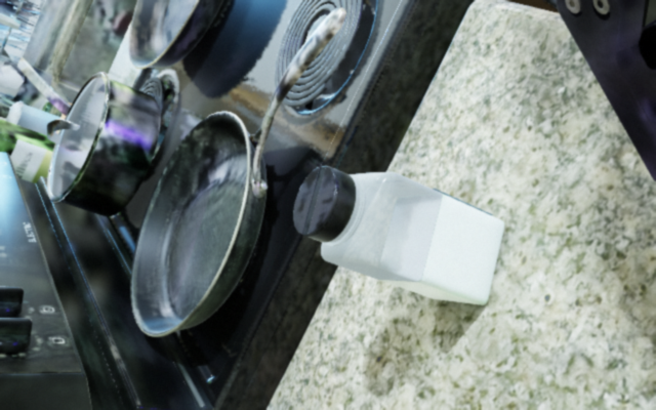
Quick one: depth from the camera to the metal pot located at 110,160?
Maybe 1267 millimeters.
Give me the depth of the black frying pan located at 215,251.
About 1017 millimeters.
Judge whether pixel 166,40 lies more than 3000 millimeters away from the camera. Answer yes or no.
No
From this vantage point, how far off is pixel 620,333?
Around 609 millimeters.
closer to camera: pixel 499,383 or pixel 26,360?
Pixel 499,383 is nearer.
